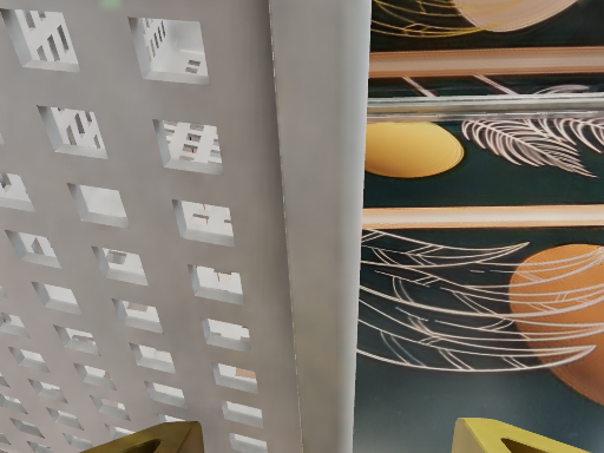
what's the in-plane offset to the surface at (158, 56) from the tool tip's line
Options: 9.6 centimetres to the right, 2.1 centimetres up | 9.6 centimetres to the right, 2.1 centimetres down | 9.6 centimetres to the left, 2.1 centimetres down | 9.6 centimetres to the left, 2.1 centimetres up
9.6 centimetres to the left, 2.1 centimetres up
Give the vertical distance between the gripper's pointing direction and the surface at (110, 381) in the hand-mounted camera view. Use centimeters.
0.2 centimetres up.
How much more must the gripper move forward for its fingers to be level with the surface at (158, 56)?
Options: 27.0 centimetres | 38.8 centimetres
27.0 centimetres
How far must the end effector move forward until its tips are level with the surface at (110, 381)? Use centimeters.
1.1 centimetres.
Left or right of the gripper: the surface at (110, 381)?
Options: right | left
left
